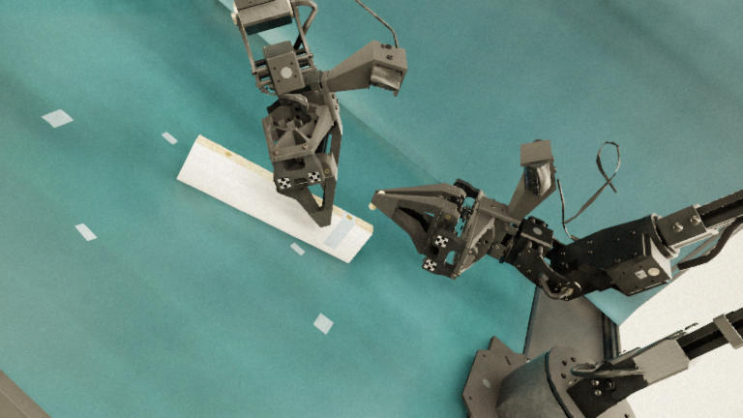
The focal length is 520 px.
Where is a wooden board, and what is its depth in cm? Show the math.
Position in the image: (276, 210)
Edge pixels: (187, 156), (363, 244)
Size in pixels = √((363 − 187)² + (244 − 156)²) = 197 px
Actual size ≈ 22.0 cm
Distance = focal length × actual size ÷ size in pixels = 520 × 22.0 ÷ 197 = 58.1 cm
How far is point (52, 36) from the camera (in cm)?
63.1
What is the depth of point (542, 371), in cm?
53.4
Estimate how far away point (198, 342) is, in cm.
44.2
